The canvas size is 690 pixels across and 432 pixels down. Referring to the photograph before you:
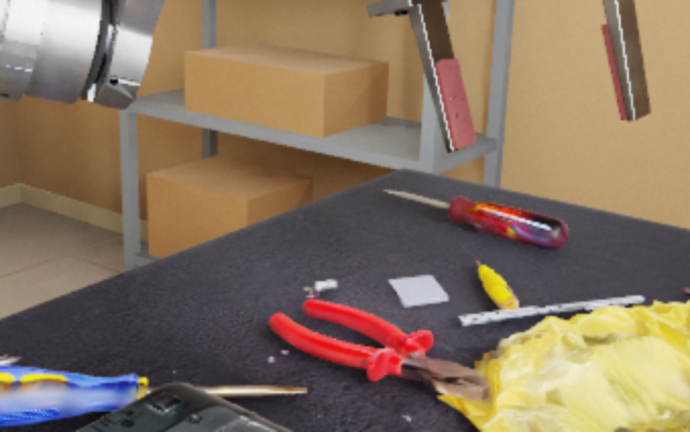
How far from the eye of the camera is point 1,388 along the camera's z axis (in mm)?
491

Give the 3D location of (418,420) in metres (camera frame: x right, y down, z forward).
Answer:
(0.041, 0.113, 0.524)

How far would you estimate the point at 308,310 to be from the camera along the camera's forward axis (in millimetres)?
636

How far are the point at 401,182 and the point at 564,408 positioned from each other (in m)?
0.482

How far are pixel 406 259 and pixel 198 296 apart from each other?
6.81 inches

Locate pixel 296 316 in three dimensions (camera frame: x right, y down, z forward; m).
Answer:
(-0.033, 0.068, 0.646)

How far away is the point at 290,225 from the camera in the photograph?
82.5 cm

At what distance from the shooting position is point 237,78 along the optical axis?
7.143 ft

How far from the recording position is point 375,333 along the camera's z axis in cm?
60.5

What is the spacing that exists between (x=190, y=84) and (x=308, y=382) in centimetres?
179.1

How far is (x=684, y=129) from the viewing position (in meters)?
1.904

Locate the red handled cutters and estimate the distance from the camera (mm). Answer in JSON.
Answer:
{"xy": [458, 384], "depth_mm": 536}

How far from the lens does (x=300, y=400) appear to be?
54.3 cm

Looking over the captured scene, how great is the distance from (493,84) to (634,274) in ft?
4.584

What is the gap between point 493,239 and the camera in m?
0.804
